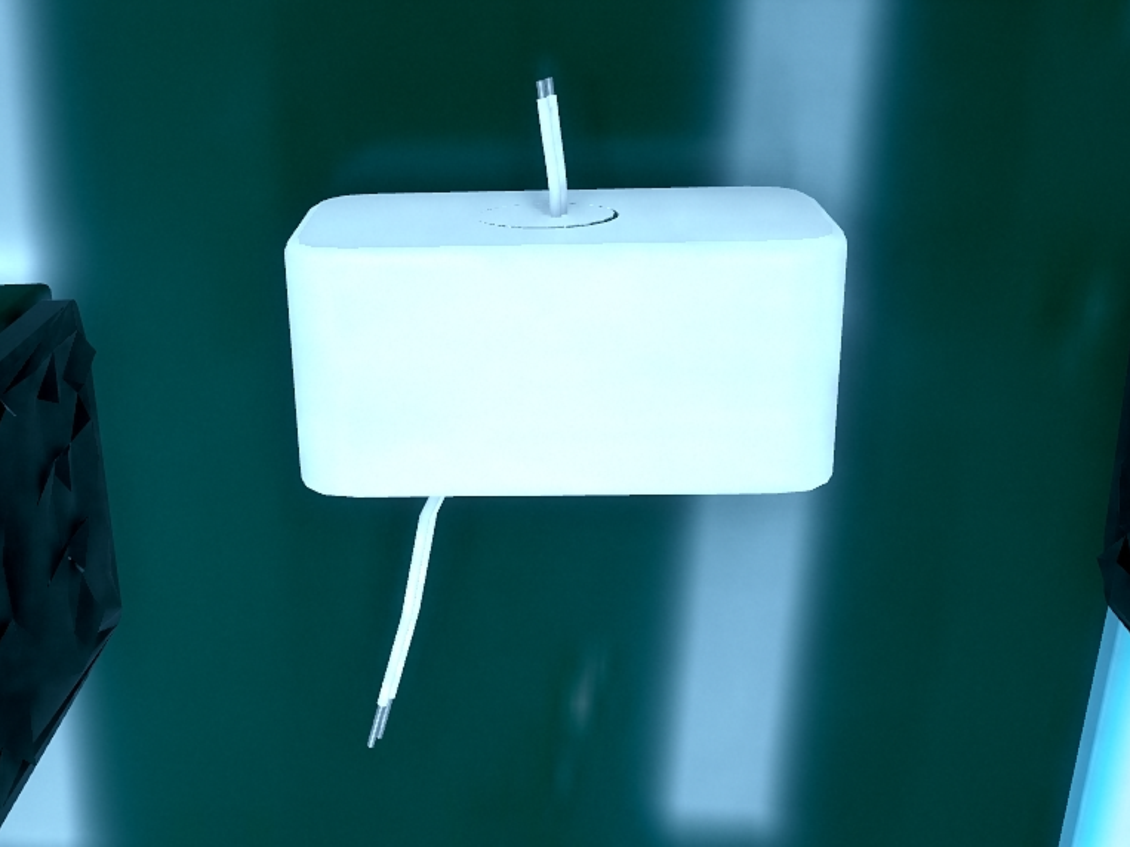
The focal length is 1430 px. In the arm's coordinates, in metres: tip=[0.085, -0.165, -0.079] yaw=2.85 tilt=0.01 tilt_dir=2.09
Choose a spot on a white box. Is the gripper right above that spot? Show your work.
White box: at (702, 335)
Going straight down, the gripper lands at: (593, 404)
Offset right in the picture ≈ 0.008 m
Offset up in the picture ≈ 0.005 m
Picture right, in the arm's axes = (cos(yaw), sin(yaw)) = (cos(2.85), sin(2.85)) = (-0.958, 0.287)
Picture up, in the arm's axes = (-sin(yaw), cos(yaw)) = (-0.287, -0.958)
Move = offset right · picture right + offset up · picture up = 0.008 · (-0.958, 0.287) + 0.005 · (-0.287, -0.958) = (-0.009, -0.002) m
Target = tip + move = (0.085, -0.165) + (-0.009, -0.002) = (0.076, -0.167) m
Distance to move = √((-0.009)² + (-0.002)²) = 0.009 m
Lined up (within 0.02 m)? 0.009 < 0.02, so yes
